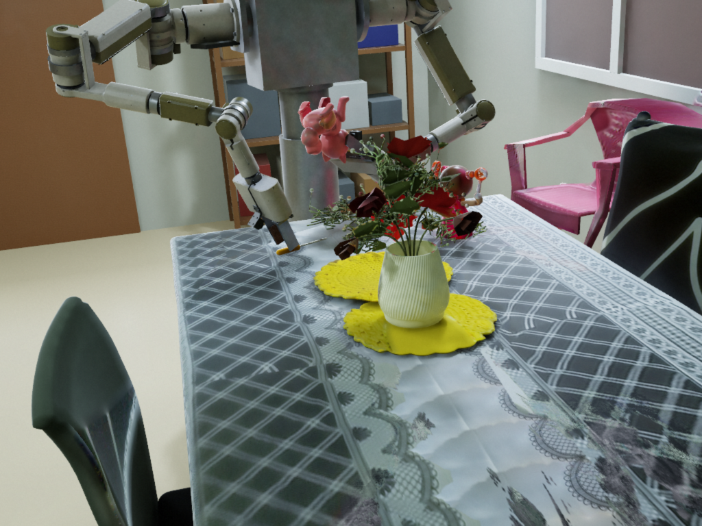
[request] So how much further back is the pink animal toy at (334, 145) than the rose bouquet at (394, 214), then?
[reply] 0.45 m.
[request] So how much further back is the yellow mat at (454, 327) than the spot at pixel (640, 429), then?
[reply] 0.31 m.
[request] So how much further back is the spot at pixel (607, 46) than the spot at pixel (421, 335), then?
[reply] 1.38 m.
